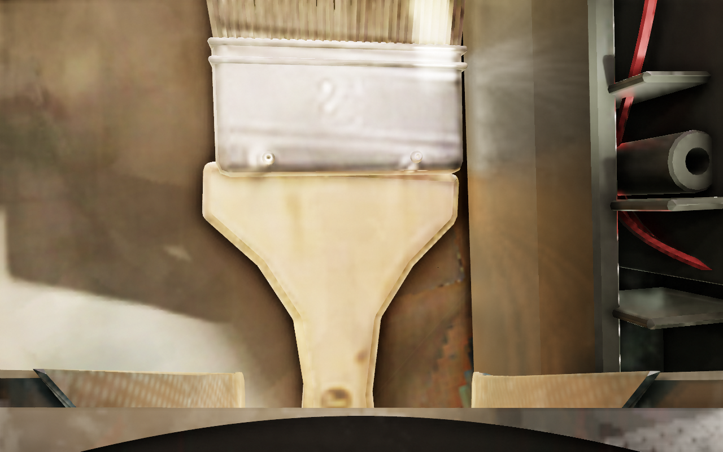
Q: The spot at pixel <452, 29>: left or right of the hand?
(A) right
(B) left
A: (A)
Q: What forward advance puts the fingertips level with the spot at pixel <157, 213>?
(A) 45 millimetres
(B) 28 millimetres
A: (B)
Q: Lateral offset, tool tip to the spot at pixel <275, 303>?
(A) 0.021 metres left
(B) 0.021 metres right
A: (A)
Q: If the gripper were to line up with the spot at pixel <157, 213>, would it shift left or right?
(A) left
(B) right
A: (A)
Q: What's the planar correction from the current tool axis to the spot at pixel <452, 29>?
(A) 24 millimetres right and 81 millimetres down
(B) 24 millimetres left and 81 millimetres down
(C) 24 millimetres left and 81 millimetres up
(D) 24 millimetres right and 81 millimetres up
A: (D)
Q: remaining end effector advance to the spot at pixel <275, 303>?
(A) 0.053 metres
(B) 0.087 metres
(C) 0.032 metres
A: (C)
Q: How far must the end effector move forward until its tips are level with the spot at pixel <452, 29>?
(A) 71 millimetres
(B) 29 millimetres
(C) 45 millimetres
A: (B)
